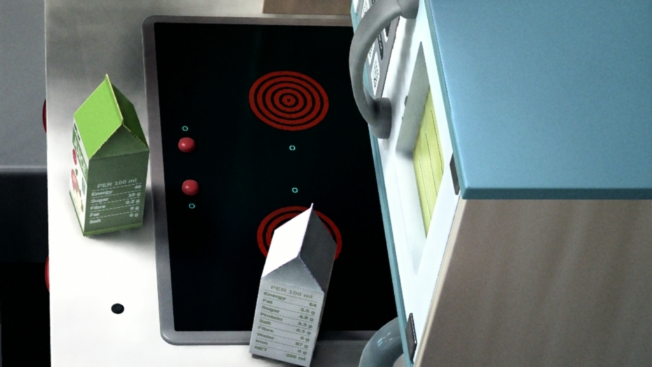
- How far does the camera sit from the white milk box near x=286, y=288? Report lengths in feet. Digits only.
= 3.8
- How far does the camera sit from the green box near x=120, y=197? Report lengths in feet. Digits only.
= 4.1
- How far does the camera sit from the spot at pixel x=20, y=174? Report lengths in feet. Digits only.
= 7.0
- How far does the camera sit from the spot at pixel x=502, y=117? Report lengths in feet. Digits only.
= 2.7
